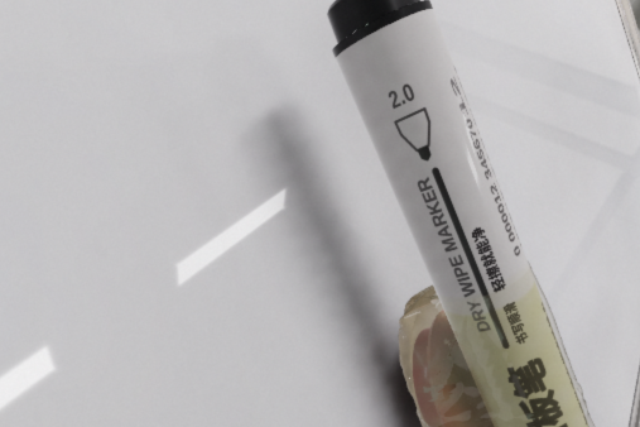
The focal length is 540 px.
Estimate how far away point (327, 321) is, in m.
0.095
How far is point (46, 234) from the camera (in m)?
0.062
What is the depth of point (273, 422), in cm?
8.2
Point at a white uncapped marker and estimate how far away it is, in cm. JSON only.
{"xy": [487, 329], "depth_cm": 8.5}
